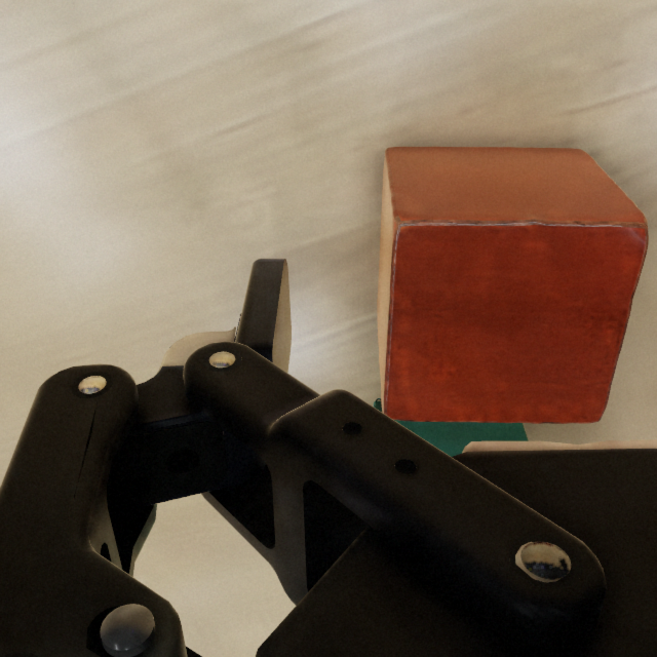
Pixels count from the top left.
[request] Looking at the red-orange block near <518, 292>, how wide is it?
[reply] 2.1 inches
